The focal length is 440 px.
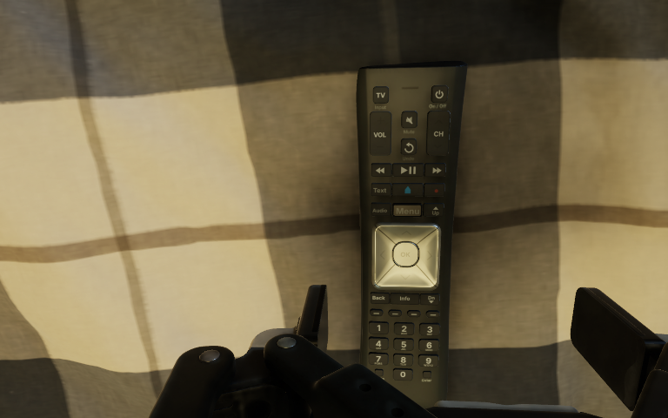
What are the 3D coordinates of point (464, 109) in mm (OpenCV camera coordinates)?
(62, -47, 208)

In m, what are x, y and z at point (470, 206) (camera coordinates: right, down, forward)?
(0.069, -0.001, 0.218)

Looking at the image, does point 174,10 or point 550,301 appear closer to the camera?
point 174,10

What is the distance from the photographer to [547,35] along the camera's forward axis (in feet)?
0.67

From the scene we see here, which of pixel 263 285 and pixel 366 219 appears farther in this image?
pixel 263 285

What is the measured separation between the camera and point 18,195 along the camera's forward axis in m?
0.22

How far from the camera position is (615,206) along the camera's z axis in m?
0.22

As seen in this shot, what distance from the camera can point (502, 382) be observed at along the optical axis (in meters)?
0.24

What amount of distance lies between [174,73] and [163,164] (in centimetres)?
4.6

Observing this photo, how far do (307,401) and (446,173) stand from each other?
140 millimetres

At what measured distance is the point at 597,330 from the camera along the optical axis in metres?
0.14

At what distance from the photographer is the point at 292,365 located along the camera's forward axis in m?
0.10

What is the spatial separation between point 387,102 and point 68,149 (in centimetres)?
16.1

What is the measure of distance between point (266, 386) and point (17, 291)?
210 millimetres

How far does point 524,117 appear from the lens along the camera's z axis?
208 millimetres

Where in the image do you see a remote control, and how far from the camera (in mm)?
[390,130], 203 mm

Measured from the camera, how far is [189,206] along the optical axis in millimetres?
233

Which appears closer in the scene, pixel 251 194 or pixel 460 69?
pixel 460 69
